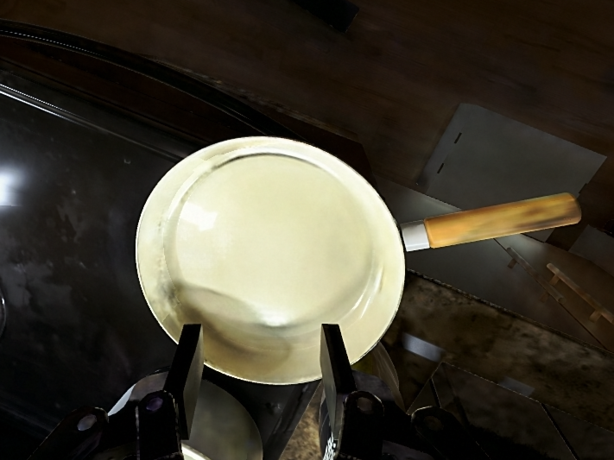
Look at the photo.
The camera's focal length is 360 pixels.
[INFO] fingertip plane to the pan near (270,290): 10.0 inches.
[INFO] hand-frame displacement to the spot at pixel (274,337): 0.5 inches right, 7.8 inches down, 9.9 inches forward.
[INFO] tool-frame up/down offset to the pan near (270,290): 5.2 inches down.
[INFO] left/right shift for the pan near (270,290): 0.3 inches right.
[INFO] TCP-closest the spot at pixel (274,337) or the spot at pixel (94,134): The spot at pixel (274,337).
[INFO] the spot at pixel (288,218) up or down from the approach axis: Down.
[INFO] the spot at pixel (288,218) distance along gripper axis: 10.0 inches.
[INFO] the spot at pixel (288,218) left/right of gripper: Right.
